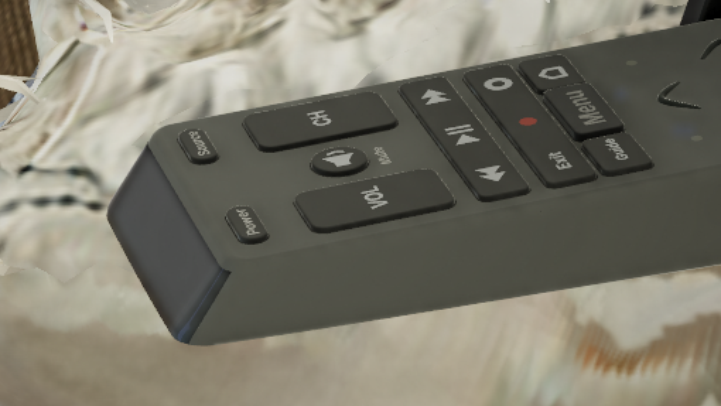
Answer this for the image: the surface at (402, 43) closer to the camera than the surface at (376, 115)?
no

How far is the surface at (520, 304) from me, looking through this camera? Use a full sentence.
The surface at (520, 304) is at a depth of 767mm.

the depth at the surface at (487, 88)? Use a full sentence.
The camera sees the surface at (487, 88) at a depth of 588mm.

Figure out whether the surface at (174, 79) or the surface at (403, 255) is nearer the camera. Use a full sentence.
Comparing how far the surface at (403, 255) and the surface at (174, 79) are from the camera, the nearer is the surface at (403, 255).

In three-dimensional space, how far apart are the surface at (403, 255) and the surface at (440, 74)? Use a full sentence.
The surface at (403, 255) and the surface at (440, 74) are 47mm apart.

